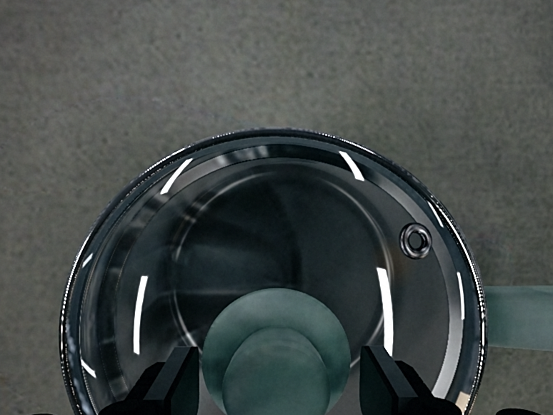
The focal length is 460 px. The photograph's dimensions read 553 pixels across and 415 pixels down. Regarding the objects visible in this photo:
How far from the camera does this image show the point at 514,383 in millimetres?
279

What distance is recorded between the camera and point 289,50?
0.264 m

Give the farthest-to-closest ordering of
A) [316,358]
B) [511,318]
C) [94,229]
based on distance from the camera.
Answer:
[511,318] → [94,229] → [316,358]

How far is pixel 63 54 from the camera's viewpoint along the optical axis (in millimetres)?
264

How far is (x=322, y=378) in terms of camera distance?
0.130m

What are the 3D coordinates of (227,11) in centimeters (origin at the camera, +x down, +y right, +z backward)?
(-11.0, -2.7, -26.2)

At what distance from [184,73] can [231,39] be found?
0.033m

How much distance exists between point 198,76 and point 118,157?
2.56 inches

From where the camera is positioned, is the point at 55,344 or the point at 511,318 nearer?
the point at 511,318

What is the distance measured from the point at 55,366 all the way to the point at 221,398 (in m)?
0.172

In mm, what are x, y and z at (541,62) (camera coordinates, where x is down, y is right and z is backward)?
(-84, 154, -264)

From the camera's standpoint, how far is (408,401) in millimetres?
109

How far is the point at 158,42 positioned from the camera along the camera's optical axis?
263mm

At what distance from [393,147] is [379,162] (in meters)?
0.110

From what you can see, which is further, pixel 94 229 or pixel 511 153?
pixel 511 153

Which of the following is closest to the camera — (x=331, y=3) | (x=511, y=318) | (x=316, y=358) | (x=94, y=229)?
(x=316, y=358)

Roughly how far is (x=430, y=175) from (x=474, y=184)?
2.7cm

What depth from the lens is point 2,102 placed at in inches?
10.48

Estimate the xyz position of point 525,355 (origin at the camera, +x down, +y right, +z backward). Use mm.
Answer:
(92, 155, -277)

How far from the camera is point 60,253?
27.3 centimetres

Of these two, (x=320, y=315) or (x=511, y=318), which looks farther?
(x=511, y=318)

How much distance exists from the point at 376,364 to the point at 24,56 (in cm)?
25.2

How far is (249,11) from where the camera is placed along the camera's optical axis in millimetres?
262
